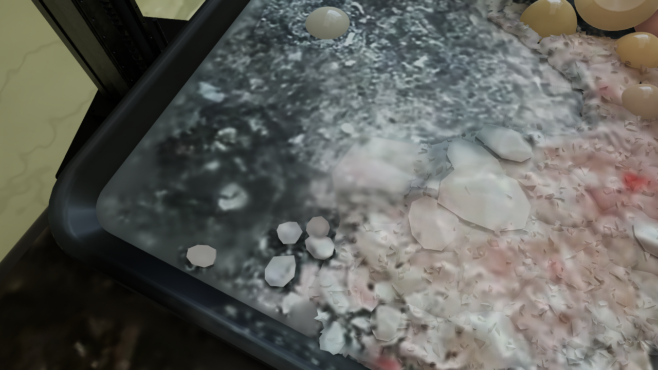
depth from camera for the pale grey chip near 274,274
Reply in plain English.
From the viewpoint of this photo, the pale grey chip near 274,274 is 8.9 inches away.
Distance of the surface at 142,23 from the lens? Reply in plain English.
By my estimate, the surface at 142,23 is 37.7 inches from the camera.
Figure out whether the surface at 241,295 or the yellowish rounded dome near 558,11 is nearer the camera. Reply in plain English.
Between the yellowish rounded dome near 558,11 and the surface at 241,295, the one closer to the camera is the surface at 241,295.
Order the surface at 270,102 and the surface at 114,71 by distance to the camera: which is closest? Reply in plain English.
Of the surface at 270,102 and the surface at 114,71, the one in front from the camera's view is the surface at 270,102.
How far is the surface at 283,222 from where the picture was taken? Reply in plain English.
Relative to the camera, the surface at 283,222 sits at a depth of 9.5 inches.
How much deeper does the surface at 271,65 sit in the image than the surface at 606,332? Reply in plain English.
The depth gap between the surface at 606,332 and the farther surface at 271,65 is 3.4 inches.
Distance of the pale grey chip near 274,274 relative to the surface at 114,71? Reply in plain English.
A straight line from the surface at 114,71 to the pale grey chip near 274,274 would be 33.0 inches long.
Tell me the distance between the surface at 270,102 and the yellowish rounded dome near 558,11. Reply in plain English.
The actual distance between the surface at 270,102 and the yellowish rounded dome near 558,11 is close to 7.3 inches.
